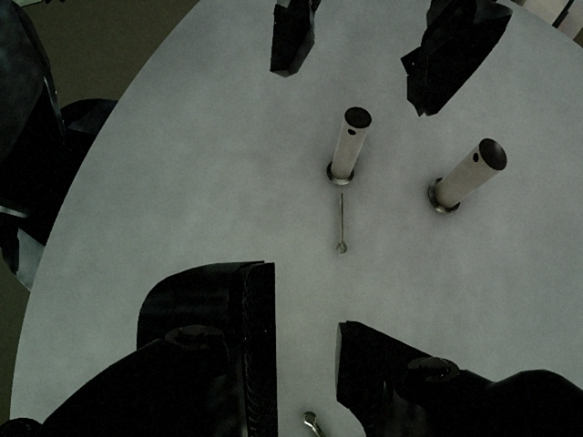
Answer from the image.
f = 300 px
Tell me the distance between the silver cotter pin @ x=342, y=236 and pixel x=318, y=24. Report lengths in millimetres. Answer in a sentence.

As the crow flies, the silver cotter pin @ x=342, y=236 to pixel x=318, y=24 is 213 mm.

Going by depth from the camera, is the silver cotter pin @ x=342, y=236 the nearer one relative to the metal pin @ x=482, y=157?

no

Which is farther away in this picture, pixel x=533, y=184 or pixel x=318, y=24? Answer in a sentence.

Between pixel x=533, y=184 and pixel x=318, y=24, the more distant from the lens is pixel x=318, y=24.

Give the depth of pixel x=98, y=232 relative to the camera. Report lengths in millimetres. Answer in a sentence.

The distance from the camera to pixel x=98, y=232 is 186 mm.

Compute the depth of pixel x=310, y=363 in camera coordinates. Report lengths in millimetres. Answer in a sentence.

The depth of pixel x=310, y=363 is 162 mm.

